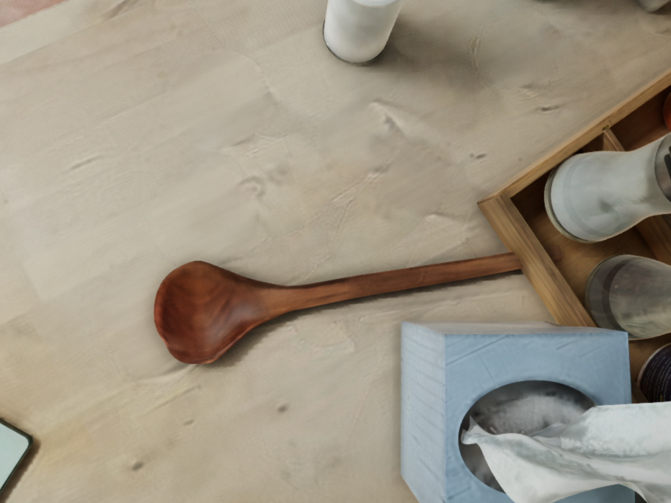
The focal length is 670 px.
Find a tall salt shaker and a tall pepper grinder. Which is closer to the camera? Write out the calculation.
Tall salt shaker: pixel (615, 204), depth ≈ 41.8 cm
Tall pepper grinder: pixel (627, 293), depth ≈ 46.9 cm
Comparison: 41.8 < 46.9
Answer: tall salt shaker
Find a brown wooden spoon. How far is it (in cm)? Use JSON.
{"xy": [202, 310], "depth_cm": 47.9}
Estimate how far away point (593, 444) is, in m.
0.35
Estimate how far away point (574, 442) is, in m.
0.36
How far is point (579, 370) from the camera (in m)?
0.38
